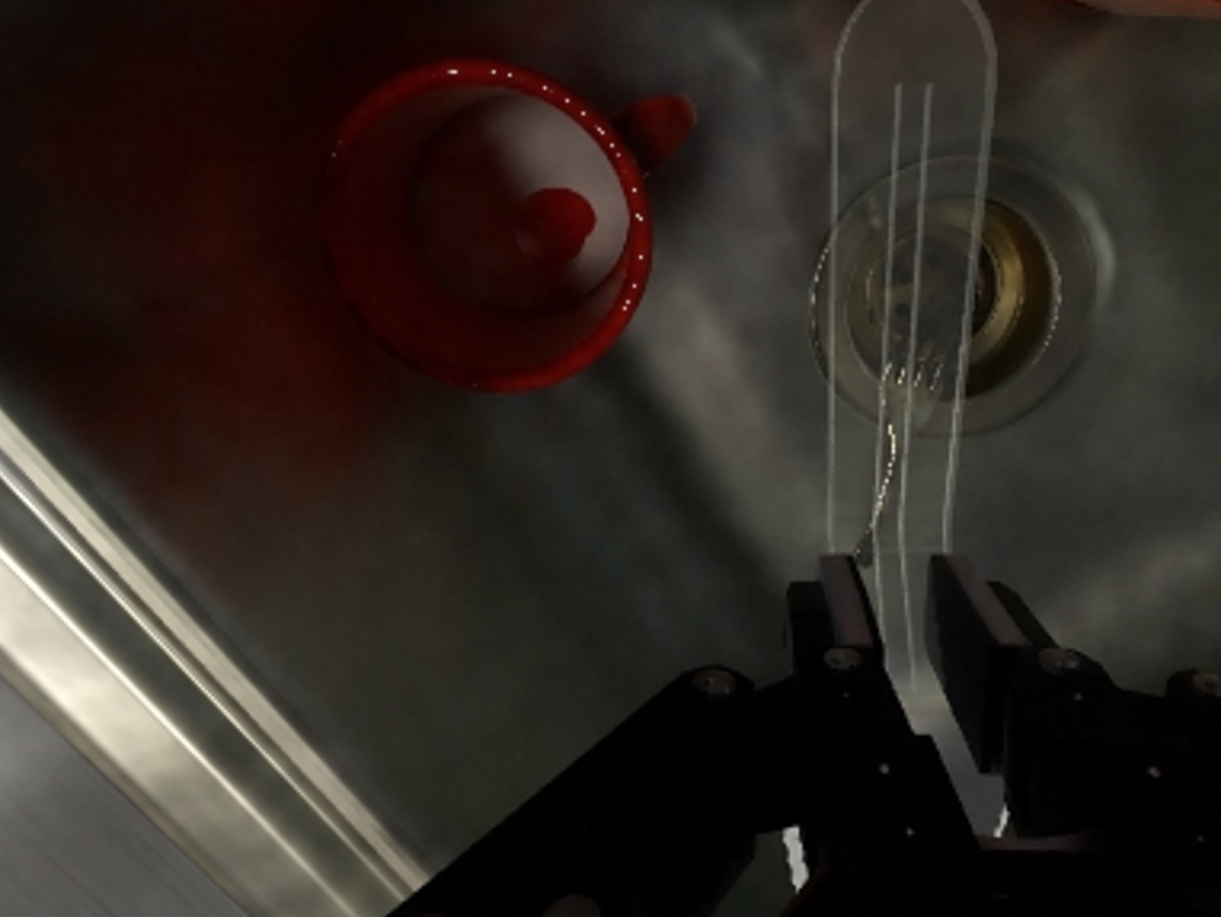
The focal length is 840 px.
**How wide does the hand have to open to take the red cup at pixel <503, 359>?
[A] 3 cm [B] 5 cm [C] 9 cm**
C

